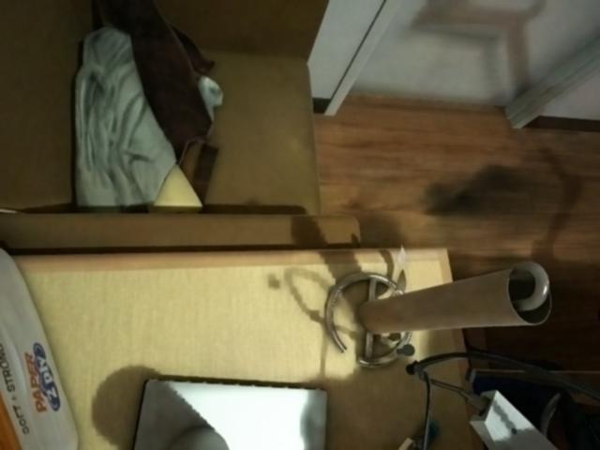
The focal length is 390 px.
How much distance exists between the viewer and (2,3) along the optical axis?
0.635 metres

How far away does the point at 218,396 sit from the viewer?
0.485m

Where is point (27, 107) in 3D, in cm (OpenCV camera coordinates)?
(-47.9, -20.7, 69.4)

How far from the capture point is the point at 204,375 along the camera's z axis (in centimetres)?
50.8

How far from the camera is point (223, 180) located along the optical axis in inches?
35.78

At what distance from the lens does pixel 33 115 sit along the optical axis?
70.9cm

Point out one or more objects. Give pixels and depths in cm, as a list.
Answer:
- metal paper towel holder (542, 284): 29.4 cm
- cardboard tube (474, 299): 34.7 cm
- dark brown cloth (165, 86): 83.1 cm
- grey shirt (137, 162): 78.5 cm

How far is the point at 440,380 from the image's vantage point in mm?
584

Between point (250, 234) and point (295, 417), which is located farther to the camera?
point (250, 234)

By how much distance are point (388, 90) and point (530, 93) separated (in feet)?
2.050

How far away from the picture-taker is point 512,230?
1636 millimetres

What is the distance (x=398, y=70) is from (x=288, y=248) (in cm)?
112.0

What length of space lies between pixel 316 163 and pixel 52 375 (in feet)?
2.413

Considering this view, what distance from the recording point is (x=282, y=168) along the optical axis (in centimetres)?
96.1

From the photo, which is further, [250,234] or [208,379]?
[250,234]

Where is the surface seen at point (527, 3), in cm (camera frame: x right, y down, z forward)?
(71.0, -69.3, 123.3)

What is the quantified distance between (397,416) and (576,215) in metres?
1.643

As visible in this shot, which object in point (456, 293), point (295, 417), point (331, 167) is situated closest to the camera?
point (456, 293)
